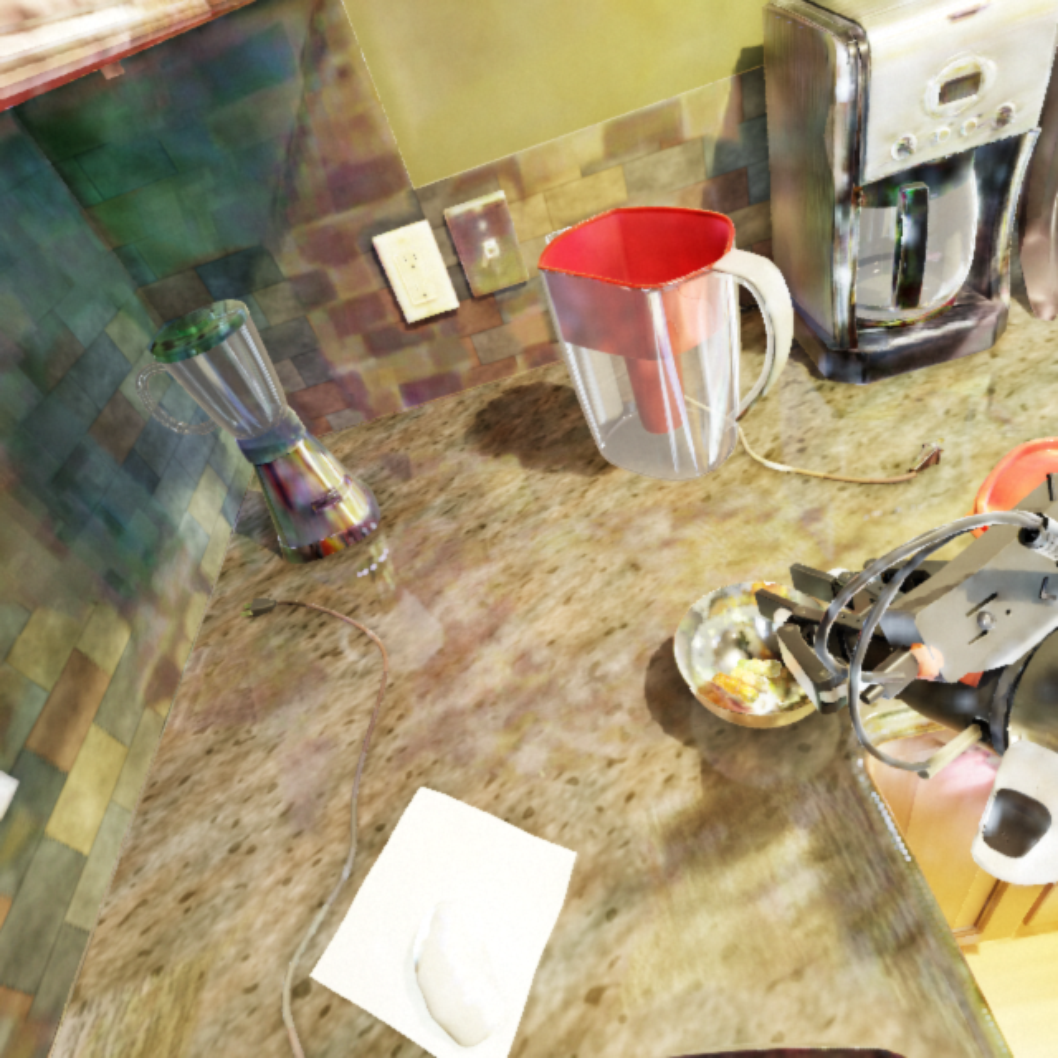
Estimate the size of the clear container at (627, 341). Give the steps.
Real size: about 27.7 cm
Edges: (636, 206), (722, 463)
Apparent size = sqrt((722 - 636)^2 + (463 - 206)^2) = 271 px
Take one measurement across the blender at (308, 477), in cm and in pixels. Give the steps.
Real size: about 17.0 cm
Edges: (284, 418), (339, 550)
Apparent size = sqrt((339 - 284)^2 + (550 - 418)^2) = 143 px
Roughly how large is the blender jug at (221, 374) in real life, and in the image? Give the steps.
Real size: about 14.4 cm
Edges: (145, 409), (267, 354)
Apparent size = sqrt((267 - 145)^2 + (409 - 354)^2) = 134 px
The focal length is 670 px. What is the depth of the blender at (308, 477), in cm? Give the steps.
Distance = focal length * real size / apparent size = 670 * 17.0 / 143 = 79.7 cm
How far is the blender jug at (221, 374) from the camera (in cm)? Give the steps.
Distance = focal length * real size / apparent size = 670 * 14.4 / 134 = 72.0 cm
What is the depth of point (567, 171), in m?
0.827
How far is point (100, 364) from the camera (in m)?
0.758
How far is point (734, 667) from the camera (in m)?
0.562
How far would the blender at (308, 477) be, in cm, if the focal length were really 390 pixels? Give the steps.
Distance = focal length * real size / apparent size = 390 * 17.0 / 143 = 46.4 cm
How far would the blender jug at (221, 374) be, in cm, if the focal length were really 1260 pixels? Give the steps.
Distance = focal length * real size / apparent size = 1260 * 14.4 / 134 = 135.4 cm
